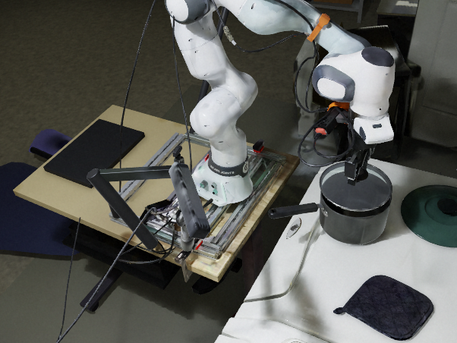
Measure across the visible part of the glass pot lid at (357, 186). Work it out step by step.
Real size ≈ 18.8 cm
Opposite edges: (319, 184), (392, 189)
Size in the image = √((392 - 319)² + (189 - 184)²) = 73 px
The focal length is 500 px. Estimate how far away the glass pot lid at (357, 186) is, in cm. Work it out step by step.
Depth = focal length × real size / size in the image = 500 × 18.8 / 73 = 128.8 cm
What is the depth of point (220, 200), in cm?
164.0
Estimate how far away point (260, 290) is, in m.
1.377
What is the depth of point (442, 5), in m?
2.318
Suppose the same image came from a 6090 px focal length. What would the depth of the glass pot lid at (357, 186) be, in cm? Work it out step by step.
Depth = focal length × real size / size in the image = 6090 × 18.8 / 73 = 1568.4 cm
